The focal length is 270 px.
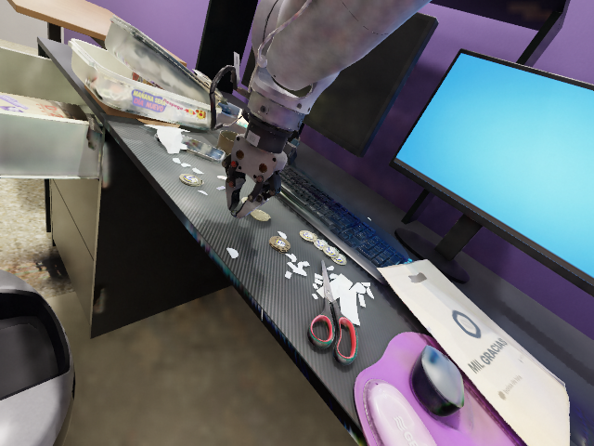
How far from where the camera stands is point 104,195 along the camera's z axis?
676 mm

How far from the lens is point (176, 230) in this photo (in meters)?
0.92

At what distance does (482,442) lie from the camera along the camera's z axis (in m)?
0.30

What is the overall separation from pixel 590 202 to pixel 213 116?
0.66 metres

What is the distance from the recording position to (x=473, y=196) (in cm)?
61.4

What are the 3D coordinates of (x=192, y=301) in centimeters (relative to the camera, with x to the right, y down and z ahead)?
(-48.6, 36.5, 124.4)

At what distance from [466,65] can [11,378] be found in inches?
49.89

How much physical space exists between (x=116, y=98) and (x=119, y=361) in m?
0.86

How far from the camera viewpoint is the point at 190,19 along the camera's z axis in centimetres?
163.8

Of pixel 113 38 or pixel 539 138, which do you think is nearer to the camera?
pixel 539 138

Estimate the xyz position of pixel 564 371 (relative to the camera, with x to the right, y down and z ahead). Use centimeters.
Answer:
(50.6, 28.0, 50.6)

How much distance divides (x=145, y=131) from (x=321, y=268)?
0.51 m

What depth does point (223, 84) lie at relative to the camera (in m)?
1.36

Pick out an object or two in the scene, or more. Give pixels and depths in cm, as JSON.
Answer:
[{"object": "monitor", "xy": [497, 126], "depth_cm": 57.7}, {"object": "cream shopping bag", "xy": [492, 370], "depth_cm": 37.8}, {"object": "white paper", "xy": [170, 140], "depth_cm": 58.8}, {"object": "computer mouse", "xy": [436, 392], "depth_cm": 30.3}]

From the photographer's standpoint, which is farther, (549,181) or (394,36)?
(394,36)

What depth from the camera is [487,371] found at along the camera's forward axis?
376 mm

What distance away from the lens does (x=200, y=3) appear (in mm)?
1562

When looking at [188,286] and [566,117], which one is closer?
[566,117]
